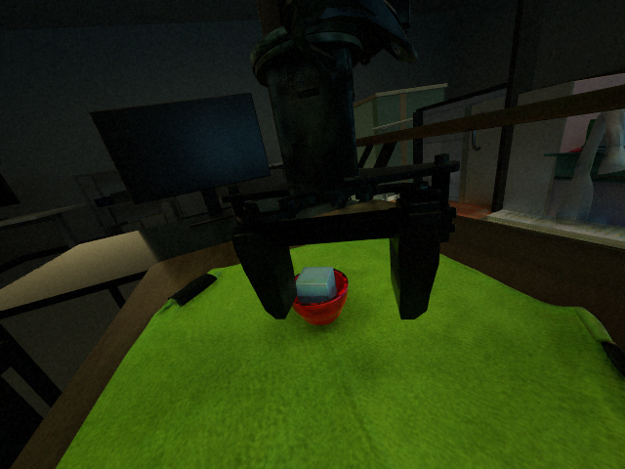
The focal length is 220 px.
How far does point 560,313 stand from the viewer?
133mm

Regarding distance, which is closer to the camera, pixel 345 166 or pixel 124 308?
pixel 345 166

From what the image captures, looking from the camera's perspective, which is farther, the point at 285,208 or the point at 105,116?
the point at 105,116

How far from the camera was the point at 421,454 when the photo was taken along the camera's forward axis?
89mm

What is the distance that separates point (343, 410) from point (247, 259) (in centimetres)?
8.8

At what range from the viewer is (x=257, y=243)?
0.094m

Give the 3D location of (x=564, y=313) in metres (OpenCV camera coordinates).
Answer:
(0.153, 0.048, 0.132)

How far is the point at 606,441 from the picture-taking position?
8.2cm

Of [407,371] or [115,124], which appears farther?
[115,124]

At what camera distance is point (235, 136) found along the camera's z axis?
90.3 cm

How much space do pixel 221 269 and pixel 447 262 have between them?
0.250 metres

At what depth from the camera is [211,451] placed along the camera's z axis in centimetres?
10.2

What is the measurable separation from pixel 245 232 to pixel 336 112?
0.194 feet

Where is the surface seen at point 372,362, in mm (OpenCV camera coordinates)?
(35, 75, 129)

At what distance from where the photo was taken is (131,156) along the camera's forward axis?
816mm

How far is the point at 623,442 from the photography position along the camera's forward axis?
0.264 ft

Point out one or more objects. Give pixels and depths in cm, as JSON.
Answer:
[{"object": "red bowl", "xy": [314, 316], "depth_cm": 14.7}]

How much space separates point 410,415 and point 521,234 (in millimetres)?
237
